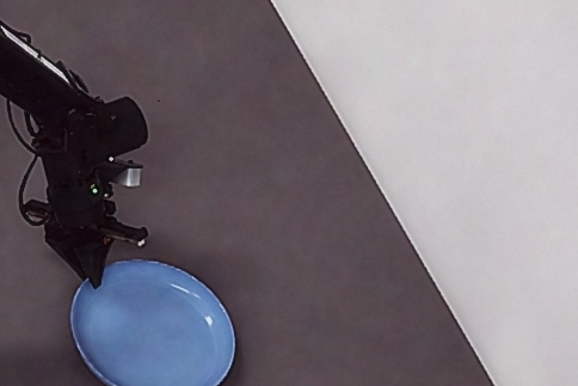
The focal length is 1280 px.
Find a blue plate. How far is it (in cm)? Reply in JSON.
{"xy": [149, 323], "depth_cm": 150.3}
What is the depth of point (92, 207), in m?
1.426
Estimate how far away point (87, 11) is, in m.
1.887
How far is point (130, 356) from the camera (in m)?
1.462
